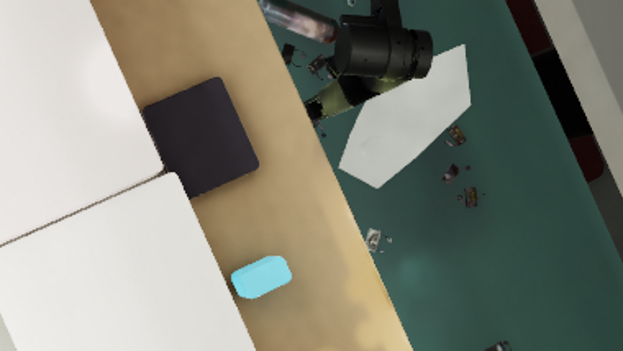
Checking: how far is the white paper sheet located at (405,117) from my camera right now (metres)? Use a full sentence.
In camera coordinates, the white paper sheet located at (405,117) has a depth of 1.84 meters.
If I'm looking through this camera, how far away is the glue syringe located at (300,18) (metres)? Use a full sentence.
The z-distance from the camera to the glue syringe located at (300,18) is 1.77 meters.
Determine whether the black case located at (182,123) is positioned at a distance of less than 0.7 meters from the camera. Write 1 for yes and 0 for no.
0
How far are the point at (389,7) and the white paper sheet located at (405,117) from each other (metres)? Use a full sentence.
A straight line from the point at (389,7) to the white paper sheet located at (405,117) would be 0.45 meters long.
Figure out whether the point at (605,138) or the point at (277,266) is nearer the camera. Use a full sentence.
Looking at the point at (277,266) and the point at (605,138), the camera sits closer to the point at (605,138).
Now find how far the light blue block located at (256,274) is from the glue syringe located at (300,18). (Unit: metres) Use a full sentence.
A string stretched from the glue syringe located at (300,18) to the light blue block located at (256,274) would measure 0.69 meters.
